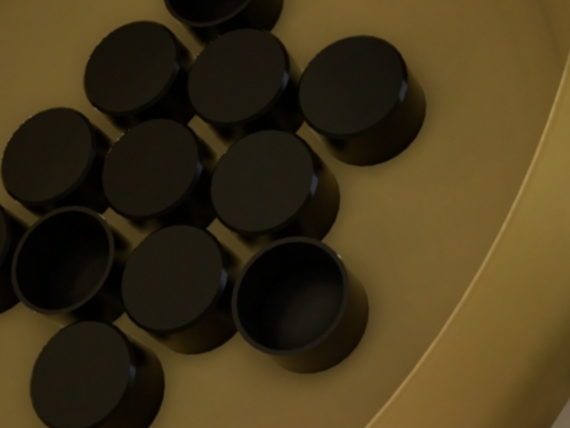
(1) i need the depth for the cap at x=263, y=206
Solution: 399 mm
(2) What's the as-the-crow-flies distance from the point at x=509, y=361 to the cap at x=263, y=206?
Solution: 185 mm
(3) Distance from camera: which is greater, the point at x=509, y=361 or the point at x=74, y=296?
Solution: the point at x=74, y=296
(4) Looking at this photo, what's the depth of the point at x=418, y=81?
Solution: 420 mm
(5) Are the camera and the point at x=400, y=305 separated by more than 500 mm?
Solution: no
(6) Estimate the distance that separates the point at x=475, y=36 and the point at x=74, y=296.
Solution: 152 mm
(7) At what distance from the camera does the point at x=546, y=99 appear?
Solution: 399 mm
(8) From this vantage point, how far off is the point at x=475, y=36?
Solution: 419 mm
